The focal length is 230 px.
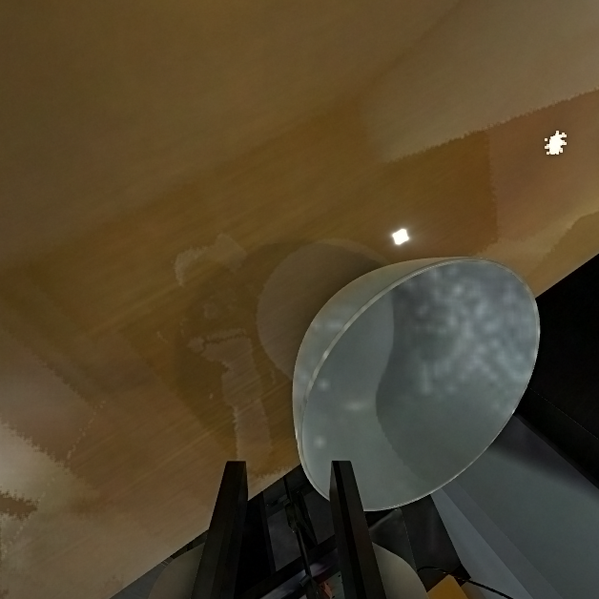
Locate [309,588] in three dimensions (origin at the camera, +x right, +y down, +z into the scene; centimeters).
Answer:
(1.2, 43.9, 38.1)

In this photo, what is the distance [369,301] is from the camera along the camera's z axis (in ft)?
0.355

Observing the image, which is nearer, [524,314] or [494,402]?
[524,314]

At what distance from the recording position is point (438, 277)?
17.4 cm

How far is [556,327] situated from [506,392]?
217mm

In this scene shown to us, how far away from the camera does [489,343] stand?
191 millimetres

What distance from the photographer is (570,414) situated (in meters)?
0.249

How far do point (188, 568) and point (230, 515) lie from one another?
1.5cm

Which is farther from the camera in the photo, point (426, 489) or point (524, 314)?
point (426, 489)

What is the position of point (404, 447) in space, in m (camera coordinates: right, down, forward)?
(0.087, 0.122, 0.204)

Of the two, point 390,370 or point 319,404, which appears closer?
point 319,404

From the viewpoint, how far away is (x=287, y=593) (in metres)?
0.424

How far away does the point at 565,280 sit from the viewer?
13.89 inches

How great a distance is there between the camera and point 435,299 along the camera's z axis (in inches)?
7.78

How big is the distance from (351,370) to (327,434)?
54 millimetres

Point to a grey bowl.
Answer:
(404, 395)

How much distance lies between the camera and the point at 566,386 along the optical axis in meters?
0.267

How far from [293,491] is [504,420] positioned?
166.4 cm
